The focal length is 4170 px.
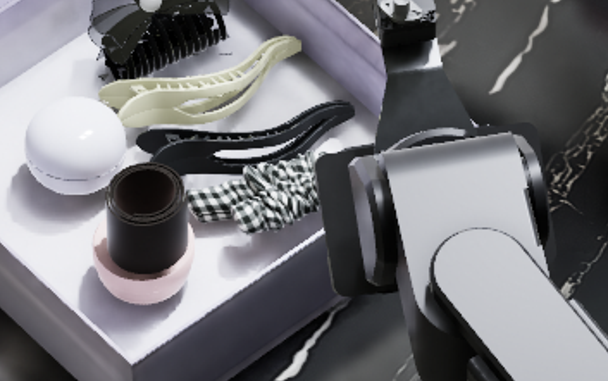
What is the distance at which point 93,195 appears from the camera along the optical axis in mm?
2130

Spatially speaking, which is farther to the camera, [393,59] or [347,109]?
[347,109]

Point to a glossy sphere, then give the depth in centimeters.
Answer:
(61, 147), 209.9 centimeters

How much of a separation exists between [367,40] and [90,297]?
7.61 inches

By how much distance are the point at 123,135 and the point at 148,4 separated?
3.28 inches

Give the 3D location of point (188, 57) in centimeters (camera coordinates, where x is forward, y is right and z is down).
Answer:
(218.5, -6.0, -7.0)

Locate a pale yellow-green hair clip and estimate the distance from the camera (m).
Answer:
[140,97], 2.136 m

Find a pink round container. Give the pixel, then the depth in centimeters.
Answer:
[142,283], 206.3 centimeters

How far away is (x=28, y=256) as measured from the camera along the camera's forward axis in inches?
82.97

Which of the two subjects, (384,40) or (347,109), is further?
(347,109)

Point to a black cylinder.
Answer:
(157, 212)

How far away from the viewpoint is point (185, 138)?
2131 mm

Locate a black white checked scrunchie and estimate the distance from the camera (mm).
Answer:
[290,195], 2090 mm

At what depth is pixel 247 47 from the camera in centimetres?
218.9

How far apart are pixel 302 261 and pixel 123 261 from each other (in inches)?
3.59

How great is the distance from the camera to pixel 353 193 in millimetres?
1845

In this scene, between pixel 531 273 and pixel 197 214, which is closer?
pixel 531 273

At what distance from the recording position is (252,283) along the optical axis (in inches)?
79.59

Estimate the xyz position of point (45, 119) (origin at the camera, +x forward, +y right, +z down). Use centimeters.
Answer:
(210.9, -13.1, -3.6)

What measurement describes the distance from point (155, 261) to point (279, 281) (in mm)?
65

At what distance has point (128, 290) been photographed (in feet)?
6.79

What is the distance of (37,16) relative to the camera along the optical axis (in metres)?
2.16

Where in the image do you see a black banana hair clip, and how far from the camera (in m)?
(195, 152), 2.118 m
